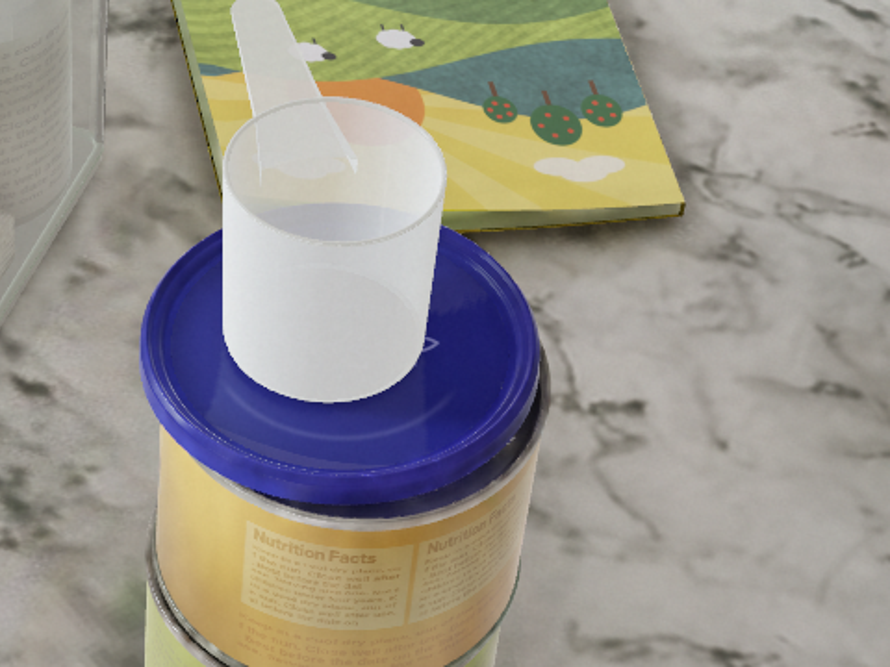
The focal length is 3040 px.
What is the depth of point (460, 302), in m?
0.667
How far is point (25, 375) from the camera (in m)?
0.816
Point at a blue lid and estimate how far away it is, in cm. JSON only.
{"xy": [301, 438], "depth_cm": 63.7}
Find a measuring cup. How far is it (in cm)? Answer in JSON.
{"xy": [349, 288], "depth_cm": 61.8}
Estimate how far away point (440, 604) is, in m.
0.657
